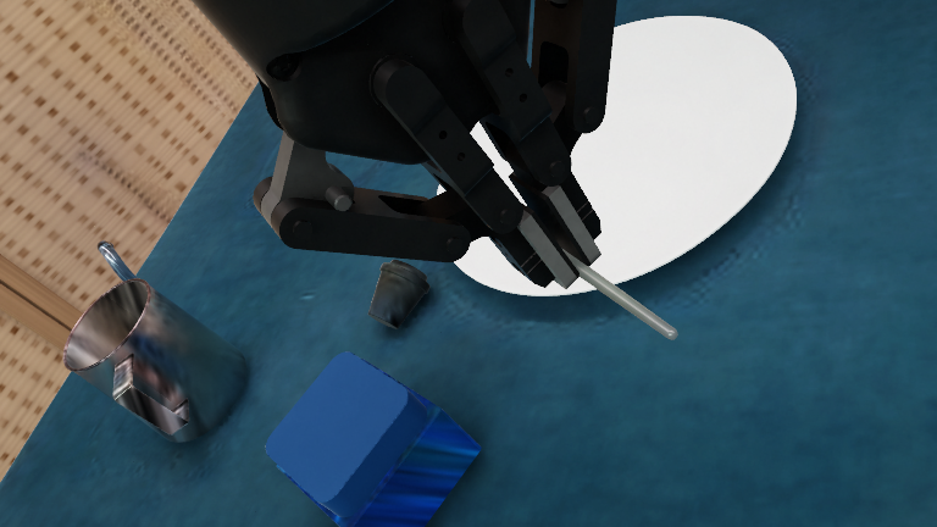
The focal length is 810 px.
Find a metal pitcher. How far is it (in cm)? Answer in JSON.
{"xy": [178, 358], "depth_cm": 46.4}
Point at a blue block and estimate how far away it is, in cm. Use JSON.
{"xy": [391, 440], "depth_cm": 34.6}
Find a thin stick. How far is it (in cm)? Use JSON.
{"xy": [633, 304], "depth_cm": 25.1}
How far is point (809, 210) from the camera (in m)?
0.372
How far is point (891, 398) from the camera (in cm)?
30.2
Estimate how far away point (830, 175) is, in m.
0.379
